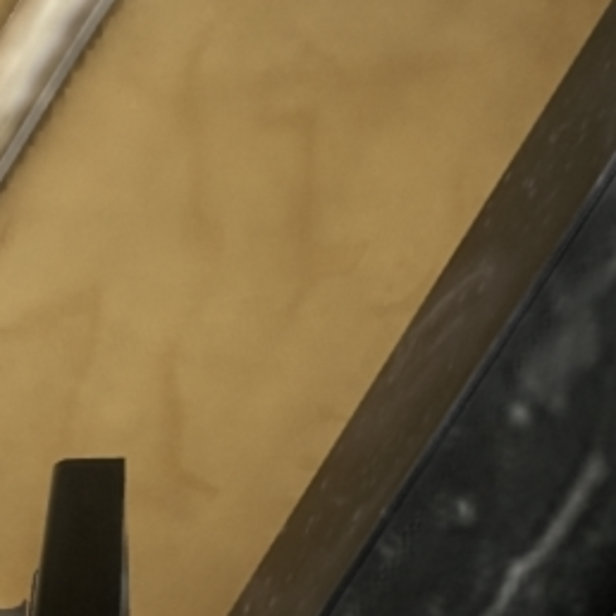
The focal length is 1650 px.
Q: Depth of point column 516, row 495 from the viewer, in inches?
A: 9.8
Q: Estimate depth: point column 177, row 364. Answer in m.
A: 0.397
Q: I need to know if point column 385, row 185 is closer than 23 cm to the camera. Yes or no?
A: no
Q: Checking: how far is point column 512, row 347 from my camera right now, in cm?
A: 24.0
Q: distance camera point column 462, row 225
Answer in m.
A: 0.394
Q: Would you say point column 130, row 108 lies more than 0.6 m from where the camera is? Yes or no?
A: no
